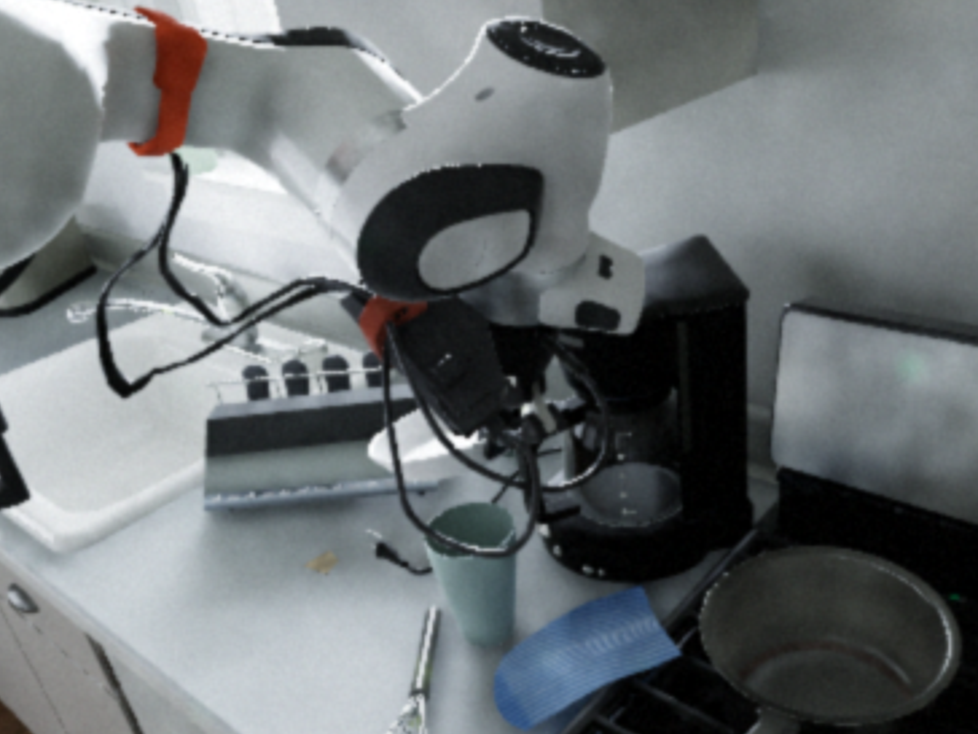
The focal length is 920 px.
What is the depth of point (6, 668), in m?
1.746
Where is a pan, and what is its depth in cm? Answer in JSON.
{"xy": [826, 686], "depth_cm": 77.9}
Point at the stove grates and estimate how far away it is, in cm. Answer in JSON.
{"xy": [952, 732], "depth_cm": 73.4}
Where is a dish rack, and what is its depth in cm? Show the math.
Location: (310, 447)
Edges: (285, 360), (301, 502)
Apparent size = sqrt((301 - 285)**2 + (502 - 360)**2) = 143 px
Physical size ~ 17.9 cm
Distance = focal length * physical size / apparent size = 920 * 17.9 / 143 = 115.2 cm
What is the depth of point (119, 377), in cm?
62.1
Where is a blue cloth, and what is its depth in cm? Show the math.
Location: (573, 649)
Edges: (494, 697), (655, 617)
Apparent size = sqrt((655 - 494)**2 + (697 - 617)**2) = 180 px
Physical size ~ 17.0 cm
Distance = focal length * physical size / apparent size = 920 * 17.0 / 180 = 86.9 cm
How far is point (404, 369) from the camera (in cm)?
56.2
